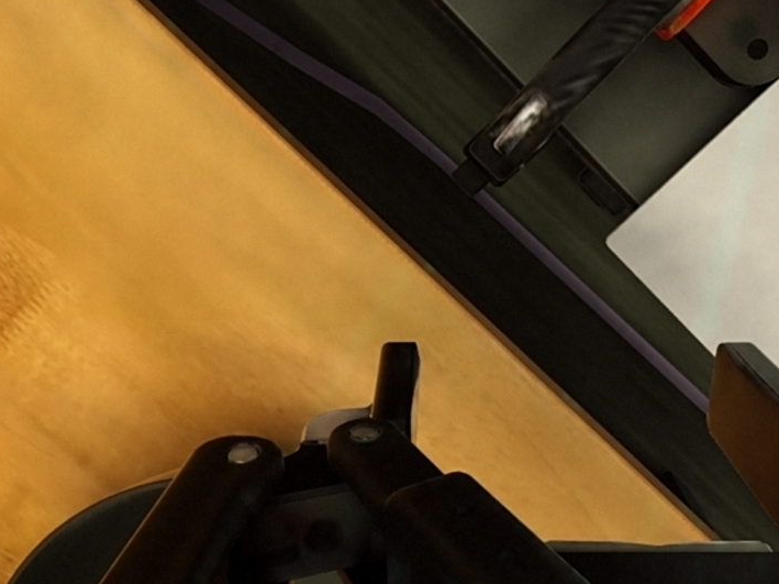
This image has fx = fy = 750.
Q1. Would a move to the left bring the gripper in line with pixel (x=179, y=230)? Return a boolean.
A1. True

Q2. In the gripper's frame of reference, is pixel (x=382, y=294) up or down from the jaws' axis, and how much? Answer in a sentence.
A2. The gripper should go 0.6 in down.

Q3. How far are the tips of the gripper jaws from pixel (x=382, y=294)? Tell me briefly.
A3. Around 4.2 in, I'd say.

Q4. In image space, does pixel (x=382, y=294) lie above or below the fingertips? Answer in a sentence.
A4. In the photo, pixel (x=382, y=294) is above the fingertips.

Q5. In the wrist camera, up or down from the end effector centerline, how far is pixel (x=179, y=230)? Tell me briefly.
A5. 0.2 in up in the wrist view.

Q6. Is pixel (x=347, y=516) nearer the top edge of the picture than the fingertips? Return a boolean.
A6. False.

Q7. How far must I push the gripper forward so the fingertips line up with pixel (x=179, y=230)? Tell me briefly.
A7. 4.1 in more.

